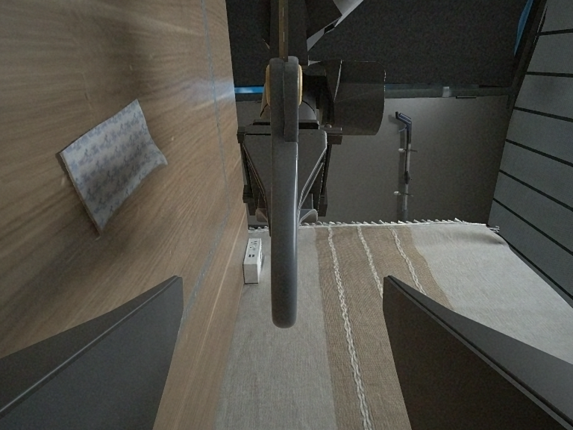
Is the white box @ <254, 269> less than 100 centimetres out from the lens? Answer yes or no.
yes

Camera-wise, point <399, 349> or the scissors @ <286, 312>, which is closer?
point <399, 349>

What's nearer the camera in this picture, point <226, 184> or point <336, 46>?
point <226, 184>

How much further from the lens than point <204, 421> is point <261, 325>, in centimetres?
23.9

